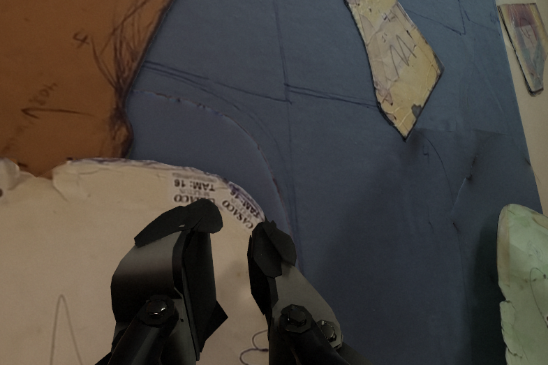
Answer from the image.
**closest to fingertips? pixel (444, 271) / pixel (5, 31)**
pixel (5, 31)

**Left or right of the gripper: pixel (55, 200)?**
left

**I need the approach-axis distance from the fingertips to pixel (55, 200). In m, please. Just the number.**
0.042

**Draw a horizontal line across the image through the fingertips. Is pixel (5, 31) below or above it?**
above

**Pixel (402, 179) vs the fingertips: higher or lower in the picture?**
higher

